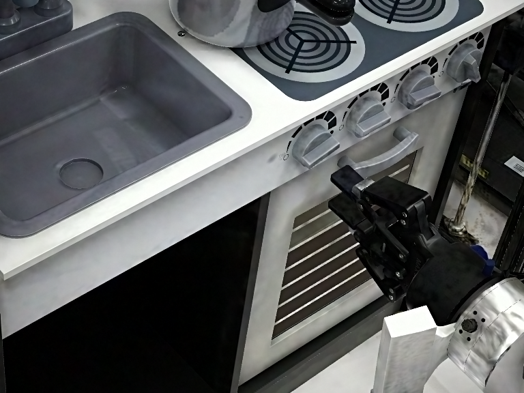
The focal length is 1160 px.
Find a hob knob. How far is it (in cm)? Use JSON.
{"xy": [316, 142], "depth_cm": 105.6}
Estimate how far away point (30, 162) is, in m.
1.03
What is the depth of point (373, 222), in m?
1.00
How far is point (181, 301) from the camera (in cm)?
129.2
